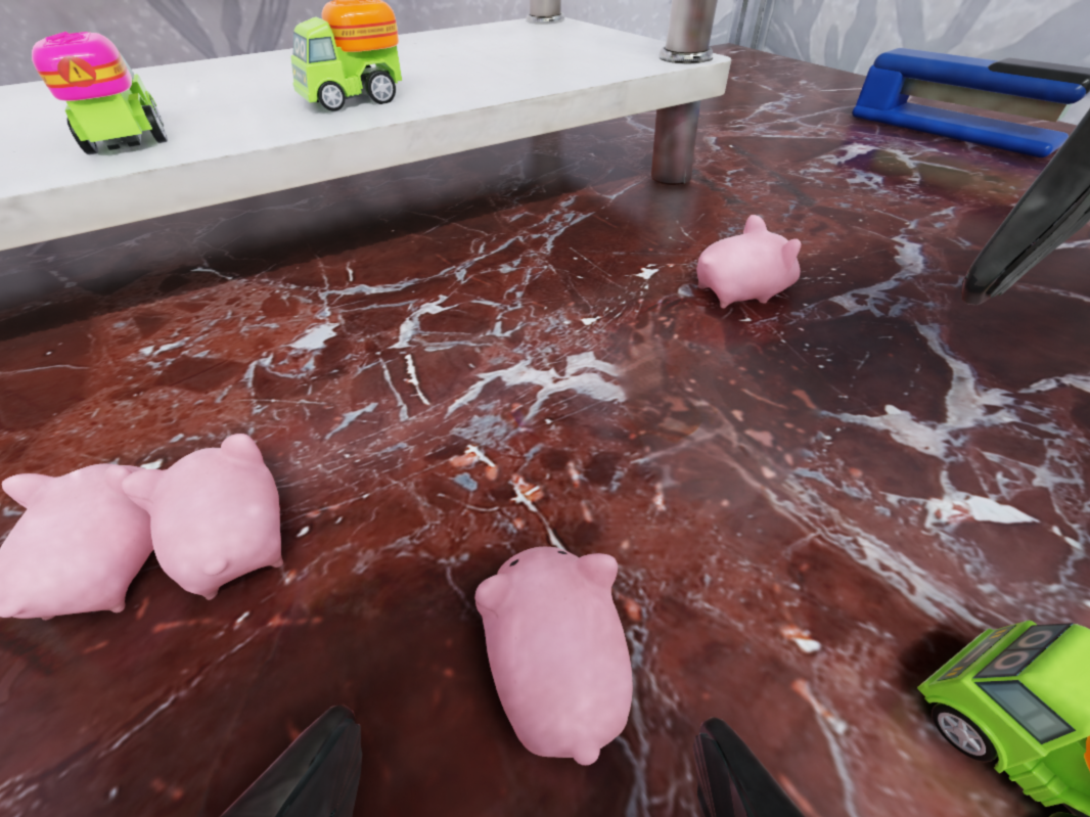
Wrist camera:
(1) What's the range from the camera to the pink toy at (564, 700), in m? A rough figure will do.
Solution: ~0.10 m
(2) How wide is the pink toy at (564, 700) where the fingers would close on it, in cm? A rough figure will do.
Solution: ~3 cm
